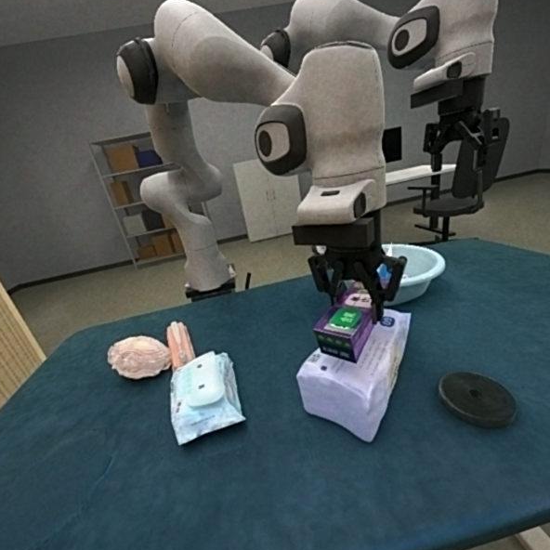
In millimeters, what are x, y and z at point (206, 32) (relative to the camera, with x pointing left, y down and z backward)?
(105, -366, -404)

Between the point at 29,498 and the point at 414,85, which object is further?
the point at 414,85

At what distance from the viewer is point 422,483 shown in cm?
32.1

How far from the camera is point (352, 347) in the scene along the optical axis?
0.34m

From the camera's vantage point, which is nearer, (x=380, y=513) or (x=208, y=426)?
(x=380, y=513)

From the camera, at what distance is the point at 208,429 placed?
0.40m

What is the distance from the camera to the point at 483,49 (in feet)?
1.56

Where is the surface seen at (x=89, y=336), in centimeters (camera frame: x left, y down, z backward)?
(54.9, 18.3, -78.4)

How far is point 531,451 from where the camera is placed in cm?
33.4

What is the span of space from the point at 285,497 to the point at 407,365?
0.29 m

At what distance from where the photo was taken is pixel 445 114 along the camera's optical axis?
561 millimetres

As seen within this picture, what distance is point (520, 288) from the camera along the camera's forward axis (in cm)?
64.2

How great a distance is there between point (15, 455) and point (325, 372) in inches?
21.18

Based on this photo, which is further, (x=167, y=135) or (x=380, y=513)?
(x=167, y=135)

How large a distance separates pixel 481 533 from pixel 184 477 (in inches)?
13.46

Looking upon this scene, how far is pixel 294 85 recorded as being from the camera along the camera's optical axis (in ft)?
1.04

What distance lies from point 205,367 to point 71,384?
35.6 cm
